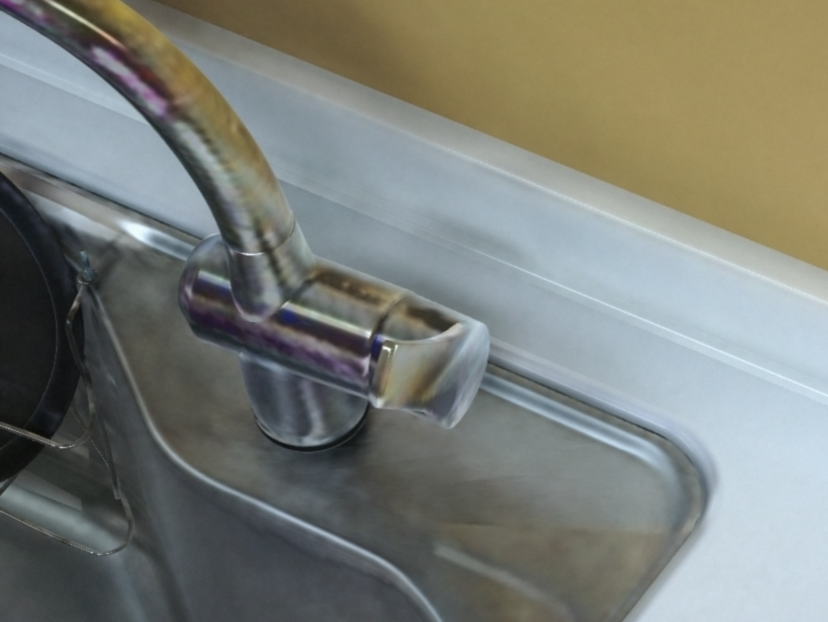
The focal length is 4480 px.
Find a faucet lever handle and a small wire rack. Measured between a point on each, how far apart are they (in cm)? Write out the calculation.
Faucet lever handle: at (449, 353), depth: about 181.4 cm
Small wire rack: at (106, 457), depth: about 209.2 cm
Difference across the image: about 17.9 cm
Depth difference = 209.2 - 181.4 = 27.8 cm
Straight-line distance = sqrt(difference across the image^2 + depth difference^2) = sqrt(17.9^2 + 27.8^2) = 33.1 cm
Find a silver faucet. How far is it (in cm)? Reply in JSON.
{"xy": [288, 315], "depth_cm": 186.2}
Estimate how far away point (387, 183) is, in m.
1.985
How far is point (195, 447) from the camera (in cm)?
194.4
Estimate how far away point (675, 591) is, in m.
1.839
